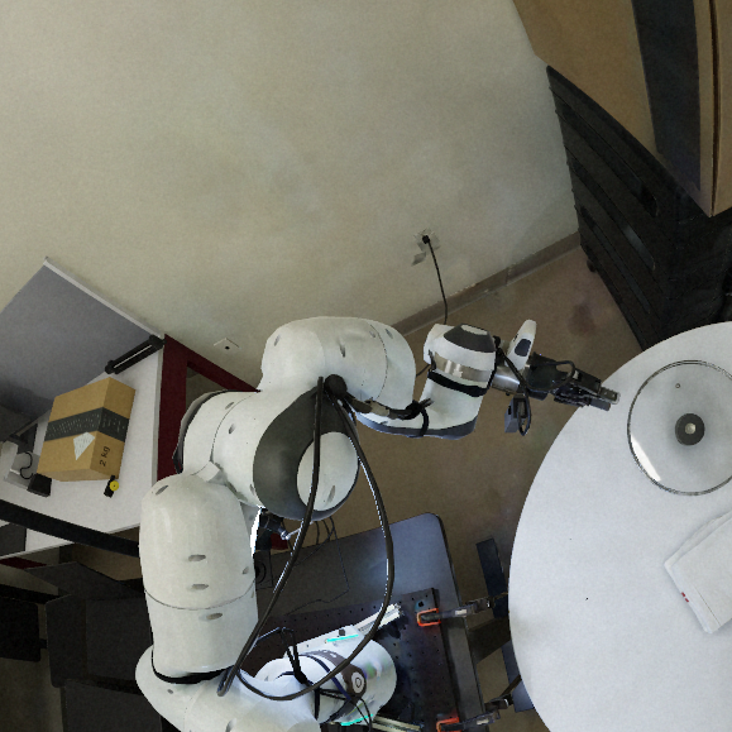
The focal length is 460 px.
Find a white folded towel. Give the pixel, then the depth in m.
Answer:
[708, 579], 0.583 m

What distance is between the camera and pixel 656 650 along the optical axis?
59.2 centimetres

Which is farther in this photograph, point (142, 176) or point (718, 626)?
point (142, 176)

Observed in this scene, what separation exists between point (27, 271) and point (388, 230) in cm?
128.9

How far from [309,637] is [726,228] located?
1243mm

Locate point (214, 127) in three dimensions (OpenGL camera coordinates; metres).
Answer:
(-0.399, 0.635, -1.075)

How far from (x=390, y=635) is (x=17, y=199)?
4.943ft

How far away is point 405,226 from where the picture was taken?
1524 millimetres

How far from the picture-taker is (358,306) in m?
1.825

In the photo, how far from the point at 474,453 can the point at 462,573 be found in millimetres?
440

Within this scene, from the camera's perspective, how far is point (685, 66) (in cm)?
45.2

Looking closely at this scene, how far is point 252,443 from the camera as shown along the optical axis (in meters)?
0.381

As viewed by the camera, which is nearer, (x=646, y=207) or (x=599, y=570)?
(x=599, y=570)

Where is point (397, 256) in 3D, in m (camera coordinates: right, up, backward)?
(0.116, 0.393, -1.634)

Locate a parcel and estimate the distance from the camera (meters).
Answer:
[99,406], 1.469 meters

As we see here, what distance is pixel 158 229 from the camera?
1.311m

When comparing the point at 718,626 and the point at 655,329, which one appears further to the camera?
the point at 655,329

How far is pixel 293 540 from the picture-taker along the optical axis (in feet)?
6.135

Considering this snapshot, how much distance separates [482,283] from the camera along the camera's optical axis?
6.076ft

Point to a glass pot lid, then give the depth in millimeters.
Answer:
(702, 415), 688 millimeters
